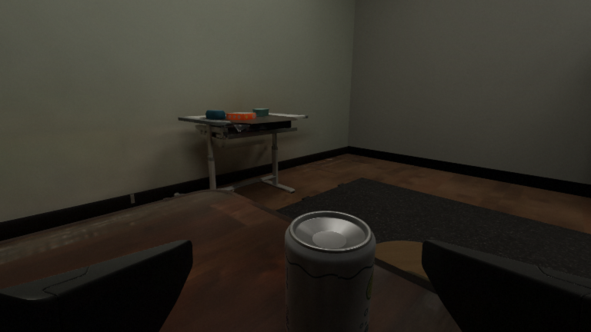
Q: What is the distance between the camera and pixel column 85, row 235?
1: 24.6 in
2: 12.5 in
A: 2
Q: What is the distance between the camera and pixel column 421, row 330?
1: 7.5 in
2: 5.1 in
3: 3.4 in
A: 1
Q: What is the distance between the camera and pixel column 178, row 284?
1: 8.7 in
2: 5.5 in
3: 3.5 in
4: 13.7 in
A: 3
Q: What is the distance between the camera and pixel column 46, row 261?
1: 10.5 in
2: 20.8 in
3: 14.8 in
4: 29.1 in
A: 1
Q: What is the distance between the camera and pixel column 385, row 289?
1: 9.1 in
2: 4.7 in
A: 1
Q: What is the distance between the camera and pixel column 31, row 289?
1: 0.2 in
2: 2.0 in
3: 1.0 in
4: 0.4 in
A: 2
